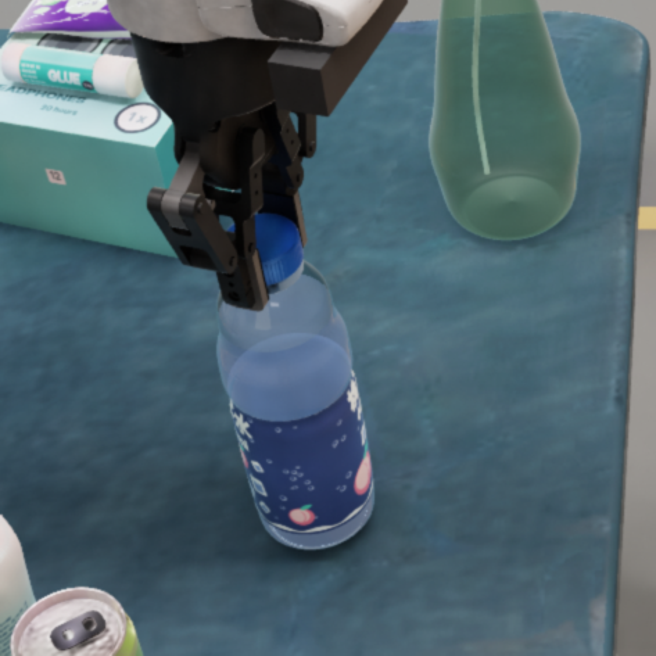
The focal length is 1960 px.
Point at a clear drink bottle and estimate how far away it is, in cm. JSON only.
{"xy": [308, 368], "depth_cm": 100.4}
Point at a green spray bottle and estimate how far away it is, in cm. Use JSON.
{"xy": [522, 142], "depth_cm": 122.6}
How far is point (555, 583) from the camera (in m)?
1.070
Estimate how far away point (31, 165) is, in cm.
128.9
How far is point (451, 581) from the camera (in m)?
1.077
